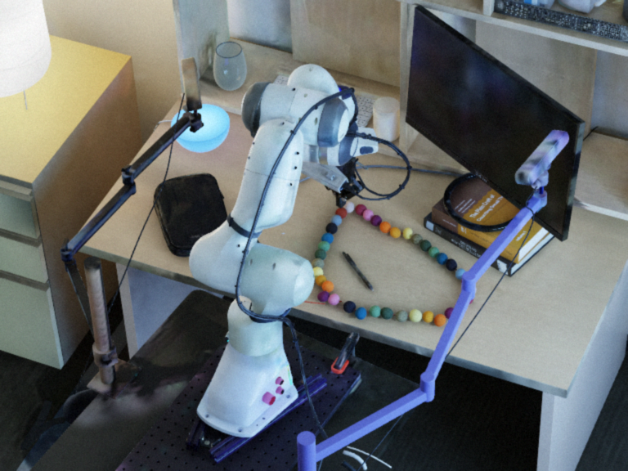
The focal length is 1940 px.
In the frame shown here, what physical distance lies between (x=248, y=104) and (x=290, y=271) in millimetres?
354

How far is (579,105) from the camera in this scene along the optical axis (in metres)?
4.668

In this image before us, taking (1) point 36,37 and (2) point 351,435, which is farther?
(1) point 36,37

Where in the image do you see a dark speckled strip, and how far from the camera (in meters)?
(541, 13), 4.274 meters

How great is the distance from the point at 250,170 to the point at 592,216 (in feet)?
3.537

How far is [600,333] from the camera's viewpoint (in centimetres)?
475.7

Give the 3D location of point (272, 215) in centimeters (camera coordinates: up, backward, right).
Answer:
(3.9, -379.2, -8.1)

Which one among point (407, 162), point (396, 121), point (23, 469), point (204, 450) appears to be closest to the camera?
point (204, 450)

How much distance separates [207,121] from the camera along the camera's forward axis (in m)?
4.712

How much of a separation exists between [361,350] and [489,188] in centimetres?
90.8

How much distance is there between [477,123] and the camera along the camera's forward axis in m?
4.337

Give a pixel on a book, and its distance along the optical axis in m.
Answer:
(468, 246), 4.454 m

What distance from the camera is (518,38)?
461.0 cm

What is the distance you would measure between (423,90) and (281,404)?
2.847 ft

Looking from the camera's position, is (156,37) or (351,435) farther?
(156,37)

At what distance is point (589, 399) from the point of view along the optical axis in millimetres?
4863

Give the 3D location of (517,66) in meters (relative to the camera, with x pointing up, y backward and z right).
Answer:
(0.405, -4.668, 0.488)

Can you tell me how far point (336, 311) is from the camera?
4.352 meters

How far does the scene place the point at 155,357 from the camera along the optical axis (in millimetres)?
4193

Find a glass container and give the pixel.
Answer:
(226, 76)
